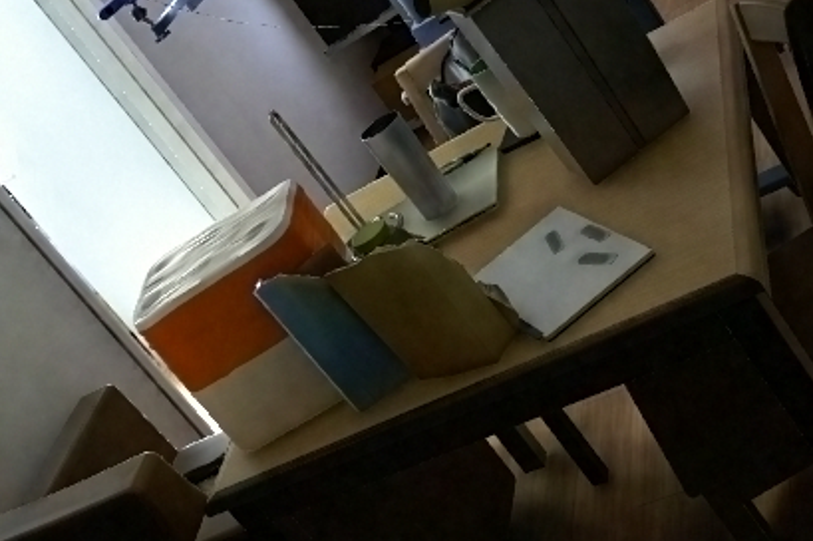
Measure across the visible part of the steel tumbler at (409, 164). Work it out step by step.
Actual size ~ 20.3 cm
Edges: (375, 121), (446, 212)
Size in the image = sqrt((446 - 375)**2 + (212 - 121)**2) = 115 px
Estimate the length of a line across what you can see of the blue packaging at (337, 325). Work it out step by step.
Actual size ~ 9.6 cm
Edges: (306, 353), (355, 310)
Size in the image = sqrt((355 - 306)**2 + (353 - 310)**2) = 65 px
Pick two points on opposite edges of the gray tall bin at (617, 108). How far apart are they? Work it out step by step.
Actual size ~ 22.1 cm
Edges: (510, 95), (627, 5)
Size in the image = sqrt((627 - 510)**2 + (95 - 5)**2) = 148 px
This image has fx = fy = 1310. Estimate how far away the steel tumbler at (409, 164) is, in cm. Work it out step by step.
Distance = focal length * actual size / size in the image = 1310 * 20.3 / 115 = 231.2 cm
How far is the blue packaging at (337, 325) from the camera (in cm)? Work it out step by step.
Distance = focal length * actual size / size in the image = 1310 * 9.6 / 65 = 193.5 cm
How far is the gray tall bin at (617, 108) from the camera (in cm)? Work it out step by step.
Distance = focal length * actual size / size in the image = 1310 * 22.1 / 148 = 195.6 cm
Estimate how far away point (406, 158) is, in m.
2.25
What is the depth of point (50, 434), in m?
2.96
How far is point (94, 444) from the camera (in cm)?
291.1
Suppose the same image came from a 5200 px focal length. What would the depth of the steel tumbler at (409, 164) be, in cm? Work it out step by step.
Distance = focal length * actual size / size in the image = 5200 * 20.3 / 115 = 917.9 cm
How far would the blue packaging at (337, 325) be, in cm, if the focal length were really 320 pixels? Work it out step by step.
Distance = focal length * actual size / size in the image = 320 * 9.6 / 65 = 47.3 cm
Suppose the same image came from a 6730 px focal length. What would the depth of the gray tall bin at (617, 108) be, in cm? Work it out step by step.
Distance = focal length * actual size / size in the image = 6730 * 22.1 / 148 = 1005.0 cm
